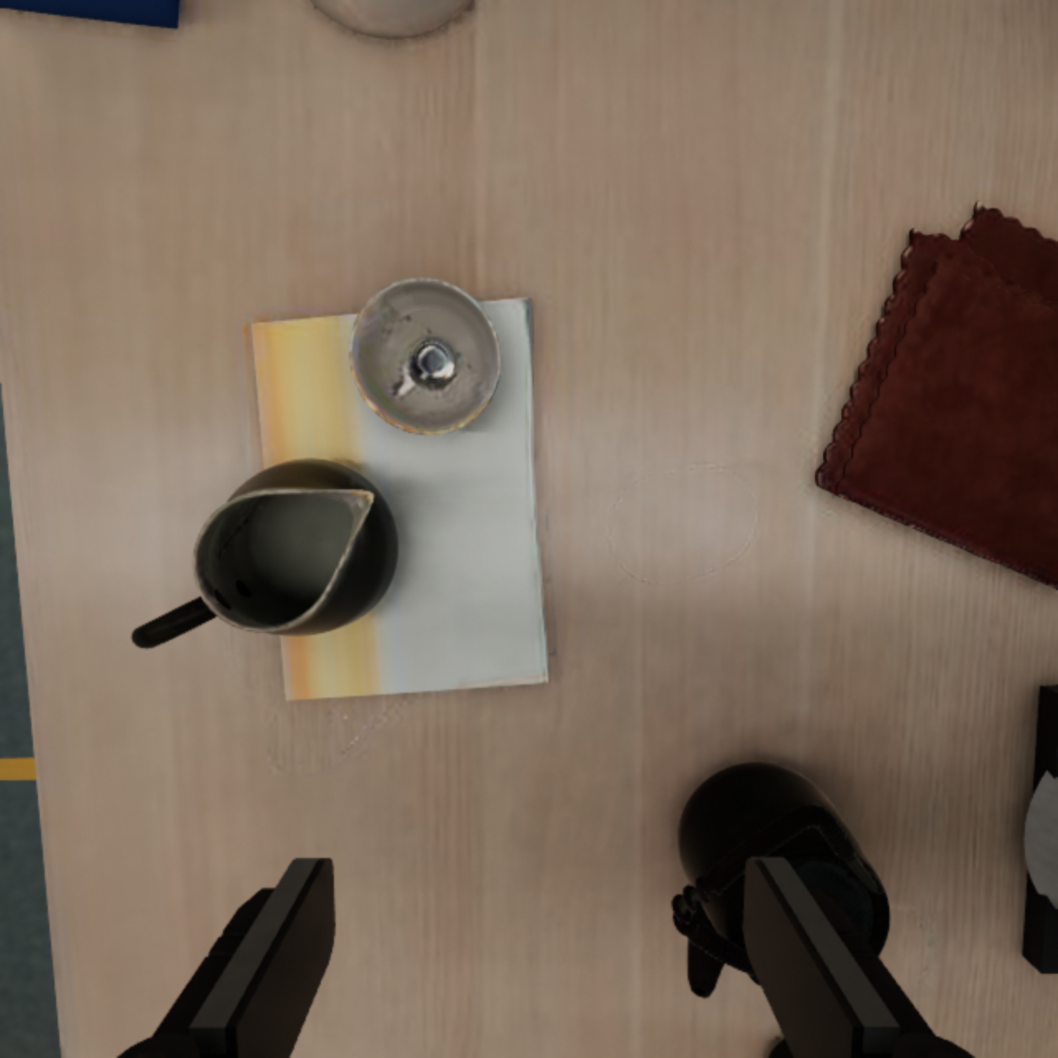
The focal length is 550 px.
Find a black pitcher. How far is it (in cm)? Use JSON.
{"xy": [291, 544], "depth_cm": 30.0}
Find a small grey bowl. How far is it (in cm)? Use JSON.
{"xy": [450, 374], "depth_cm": 28.8}
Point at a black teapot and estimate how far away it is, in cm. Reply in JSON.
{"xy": [757, 820], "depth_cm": 27.4}
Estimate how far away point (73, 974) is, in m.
0.33
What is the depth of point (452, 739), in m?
0.32
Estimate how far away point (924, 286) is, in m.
0.29
